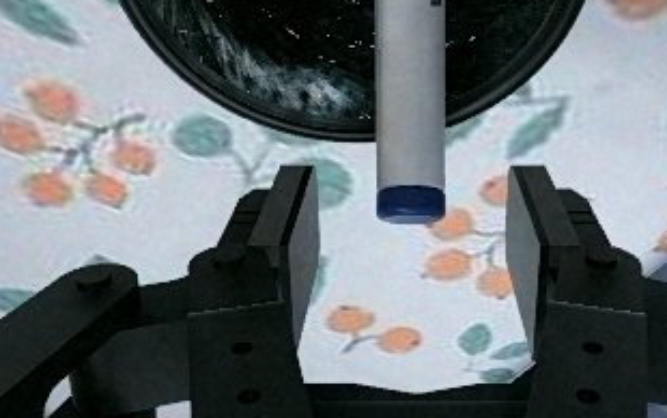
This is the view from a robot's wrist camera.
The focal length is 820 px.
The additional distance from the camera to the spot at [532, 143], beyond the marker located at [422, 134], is 15.0 centimeters.
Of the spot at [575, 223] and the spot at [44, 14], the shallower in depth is the spot at [575, 223].
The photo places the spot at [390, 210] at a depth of 15.9 centimeters.
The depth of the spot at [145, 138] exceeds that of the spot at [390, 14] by 15.6 centimeters.
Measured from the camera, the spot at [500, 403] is 9.5 centimeters away.
